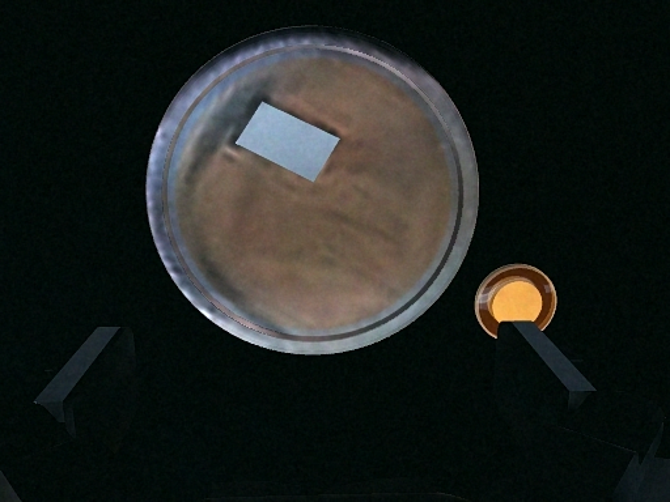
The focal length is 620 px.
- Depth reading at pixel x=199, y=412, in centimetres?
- 23.6 cm
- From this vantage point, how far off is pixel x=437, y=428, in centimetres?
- 24.2 cm
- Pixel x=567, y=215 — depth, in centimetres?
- 22.1 cm
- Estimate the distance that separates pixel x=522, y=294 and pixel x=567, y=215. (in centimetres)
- 3.3 cm
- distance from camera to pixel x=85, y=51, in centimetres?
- 20.0 cm
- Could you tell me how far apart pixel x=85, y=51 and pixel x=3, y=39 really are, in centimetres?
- 2.6 cm
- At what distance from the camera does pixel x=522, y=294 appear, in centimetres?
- 22.2 cm
